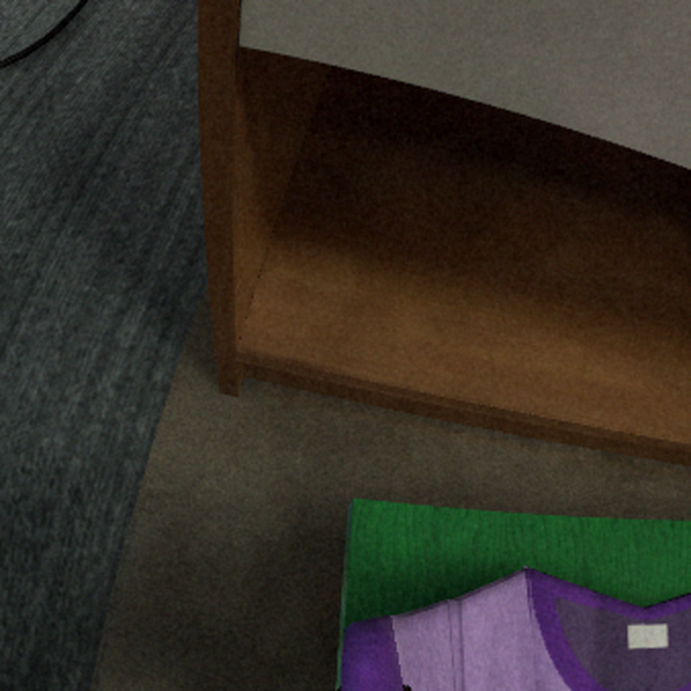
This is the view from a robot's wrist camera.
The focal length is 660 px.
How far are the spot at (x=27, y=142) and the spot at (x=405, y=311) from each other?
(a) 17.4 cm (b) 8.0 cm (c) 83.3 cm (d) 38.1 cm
d
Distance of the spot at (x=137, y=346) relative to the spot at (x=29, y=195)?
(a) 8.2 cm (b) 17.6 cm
b
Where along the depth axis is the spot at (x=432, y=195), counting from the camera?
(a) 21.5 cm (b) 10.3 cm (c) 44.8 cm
c
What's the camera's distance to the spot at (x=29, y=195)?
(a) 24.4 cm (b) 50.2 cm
b
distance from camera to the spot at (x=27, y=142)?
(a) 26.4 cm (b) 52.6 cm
b
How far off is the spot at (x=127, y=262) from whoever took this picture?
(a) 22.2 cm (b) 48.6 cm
b
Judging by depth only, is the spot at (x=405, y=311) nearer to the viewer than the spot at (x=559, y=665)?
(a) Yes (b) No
b
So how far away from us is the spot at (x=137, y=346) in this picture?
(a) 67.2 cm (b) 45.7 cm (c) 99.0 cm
b
